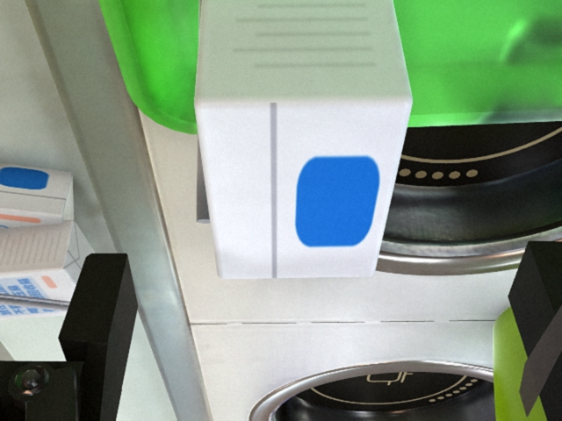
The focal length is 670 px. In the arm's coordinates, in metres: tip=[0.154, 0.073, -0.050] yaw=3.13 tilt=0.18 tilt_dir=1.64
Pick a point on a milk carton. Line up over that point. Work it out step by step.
Milk carton: at (331, 144)
Where the gripper would land: (317, 180)
Gap right in the picture: about 0.003 m
Gap up in the picture: about 0.011 m
Picture right, in the arm's axes = (cos(yaw), sin(yaw)) = (cos(3.13), sin(3.13)) = (-1.000, 0.012)
Picture up, in the arm's axes = (-sin(yaw), cos(yaw)) = (-0.012, -1.000)
Move = gap right * picture right + gap up * picture up = 0.003 * (-1.000, 0.012) + 0.011 * (-0.012, -1.000) = (-0.003, -0.011) m
Target = tip + move = (0.154, 0.073) + (-0.003, -0.011) = (0.151, 0.062) m
Distance to move = sqrt((-0.003)^2 + (-0.011)^2) = 0.011 m
Lined up already (within 0.02 m)? 0.011 < 0.02, so yes
